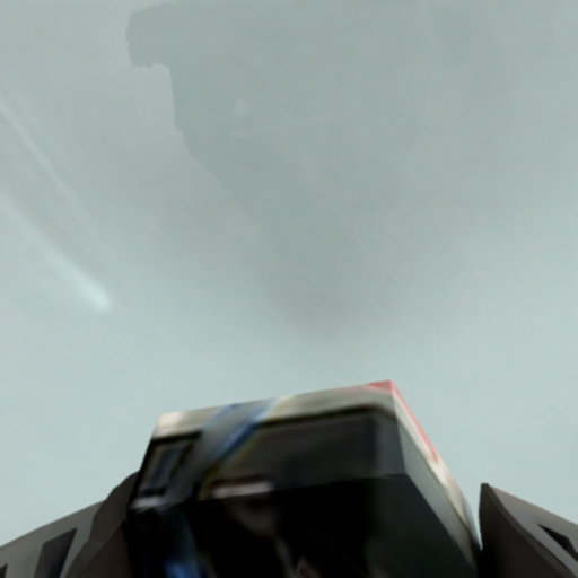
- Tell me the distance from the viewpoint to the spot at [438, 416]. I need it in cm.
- Approximately 17.0cm
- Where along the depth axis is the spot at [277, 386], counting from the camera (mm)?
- Approximately 164mm
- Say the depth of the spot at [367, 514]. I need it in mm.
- Approximately 72mm
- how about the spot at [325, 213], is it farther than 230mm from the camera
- No
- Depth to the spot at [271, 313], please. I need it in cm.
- Approximately 15.1cm
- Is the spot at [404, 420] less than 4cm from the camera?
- No
